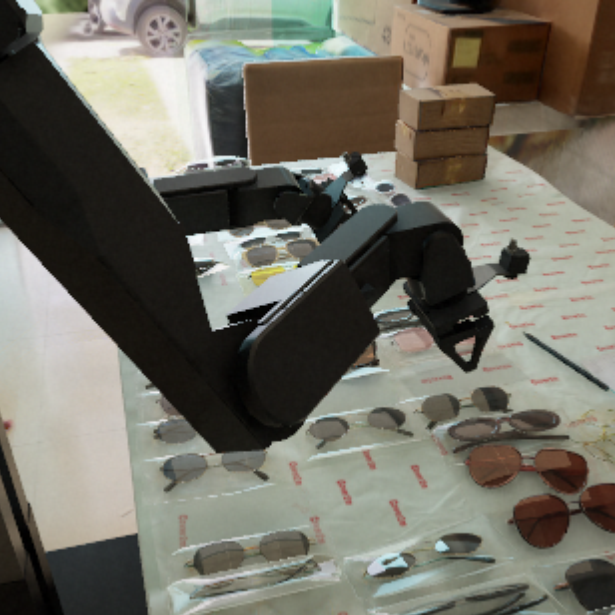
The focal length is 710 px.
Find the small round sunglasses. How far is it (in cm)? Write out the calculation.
Pixel: (446, 406)
Edge pixels: (411, 418), (523, 398)
Span in pixels = sqrt((523 - 411)^2 + (418 - 398)^2) = 114 px
Physical span ≈ 15.8 cm
Depth = focal length * physical span / span in pixels = 710 * 15.8 / 114 = 98.4 cm
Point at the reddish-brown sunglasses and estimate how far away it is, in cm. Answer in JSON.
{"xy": [614, 514], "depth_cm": 77.3}
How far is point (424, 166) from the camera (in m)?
1.581
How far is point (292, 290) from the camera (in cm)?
59.7
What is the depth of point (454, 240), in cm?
74.2
